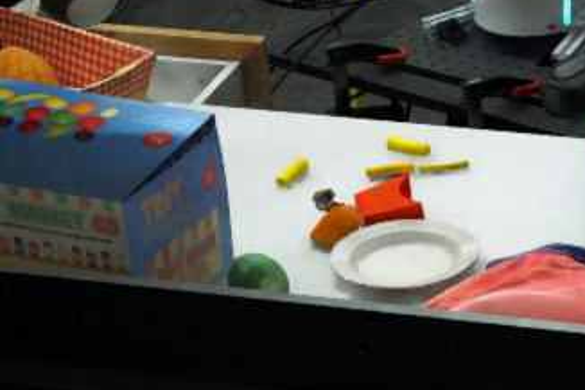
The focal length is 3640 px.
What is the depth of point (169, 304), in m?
3.615
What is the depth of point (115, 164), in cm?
371.2
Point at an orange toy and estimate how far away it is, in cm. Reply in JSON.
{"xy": [334, 221], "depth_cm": 388.6}
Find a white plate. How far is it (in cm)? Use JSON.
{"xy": [413, 243], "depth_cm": 388.8}
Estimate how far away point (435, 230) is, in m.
3.887
